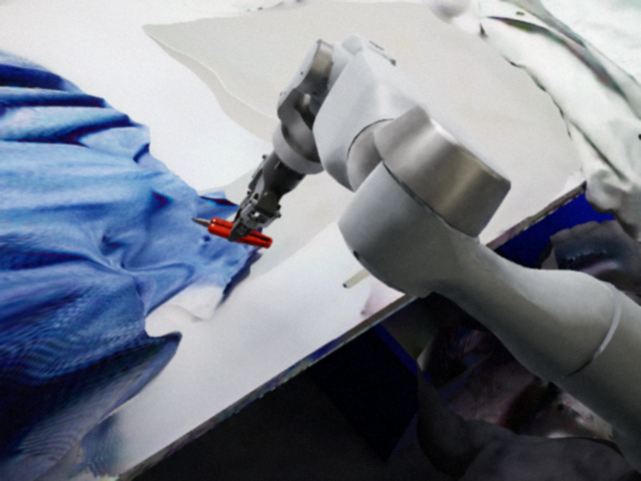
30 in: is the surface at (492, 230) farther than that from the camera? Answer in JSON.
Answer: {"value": true}
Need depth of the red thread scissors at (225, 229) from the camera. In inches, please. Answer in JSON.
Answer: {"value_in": 46.9}
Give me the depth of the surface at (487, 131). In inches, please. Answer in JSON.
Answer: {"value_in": 59.9}
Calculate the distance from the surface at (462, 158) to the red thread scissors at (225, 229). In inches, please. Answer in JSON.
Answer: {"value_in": 24.4}
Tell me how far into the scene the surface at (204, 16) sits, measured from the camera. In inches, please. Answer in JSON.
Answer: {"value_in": 62.9}
